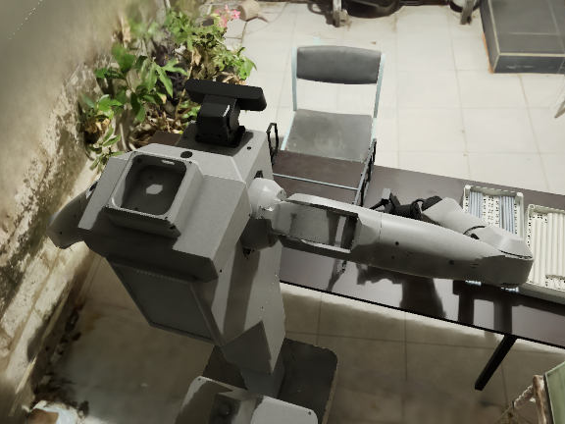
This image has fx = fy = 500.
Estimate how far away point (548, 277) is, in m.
1.51
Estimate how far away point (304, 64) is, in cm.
252.6
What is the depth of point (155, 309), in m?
1.02
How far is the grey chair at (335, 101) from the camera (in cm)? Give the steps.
Real size ≈ 45.5 cm
Endpoints: (292, 96), (378, 107)
Apparent size = √((378 - 292)² + (107 - 96)²) = 87 px
Depth = focal length × real size / apparent size = 500 × 45.5 / 87 = 261.5 cm
